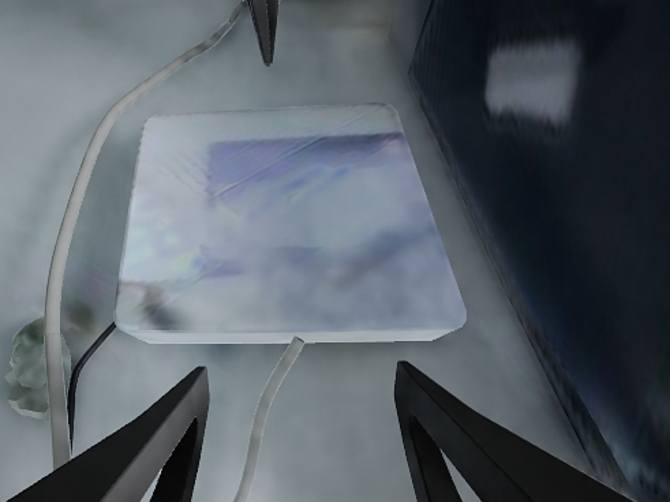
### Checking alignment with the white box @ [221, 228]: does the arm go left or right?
left

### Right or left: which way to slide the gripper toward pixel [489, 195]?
right

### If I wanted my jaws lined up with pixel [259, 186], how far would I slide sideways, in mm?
left by 18 millimeters

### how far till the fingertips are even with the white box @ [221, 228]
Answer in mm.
61 millimeters

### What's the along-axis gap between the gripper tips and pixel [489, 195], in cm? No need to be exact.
8 centimeters

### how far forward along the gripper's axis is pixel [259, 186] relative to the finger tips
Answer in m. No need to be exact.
0.08 meters

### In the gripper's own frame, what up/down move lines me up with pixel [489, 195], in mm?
up by 38 millimeters

